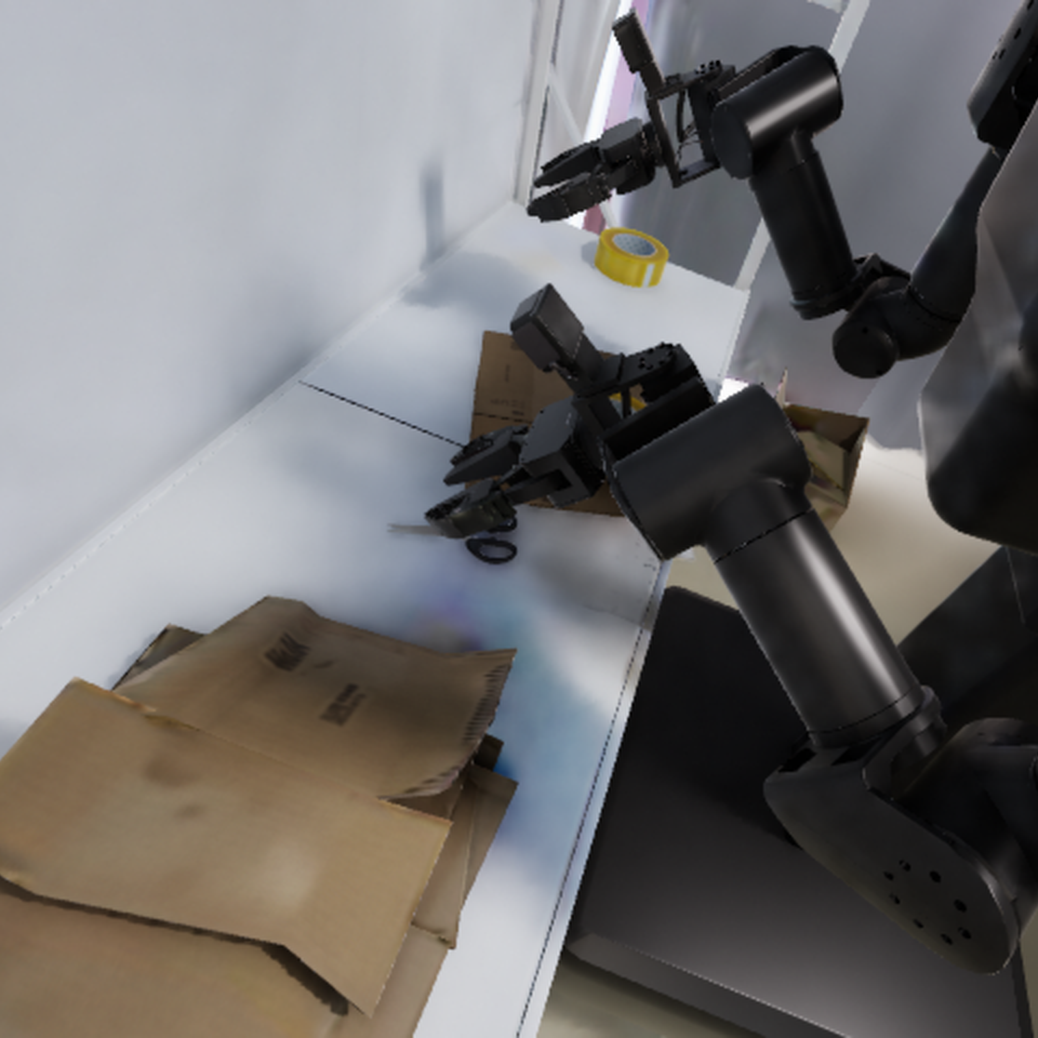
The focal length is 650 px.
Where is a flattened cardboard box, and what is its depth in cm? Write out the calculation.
Position in the image: (331, 840)
Opposite edges: (58, 692), (447, 835)
Span in the image = √((447 − 58)² + (835 − 692)²) = 414 px
Real span ≈ 23.9 cm
Distance = focal length × real span / span in the image = 650 × 23.9 / 414 = 37.5 cm
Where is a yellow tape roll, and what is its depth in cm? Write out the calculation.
Position in the image: (623, 260)
Opposite edges: (597, 246), (663, 268)
Span in the image = √((663 − 597)² + (268 − 246)²) = 70 px
Real span ≈ 12.2 cm
Distance = focal length × real span / span in the image = 650 × 12.2 / 70 = 113.3 cm
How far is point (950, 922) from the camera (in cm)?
32.0
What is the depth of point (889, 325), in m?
0.71
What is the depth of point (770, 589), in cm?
39.5
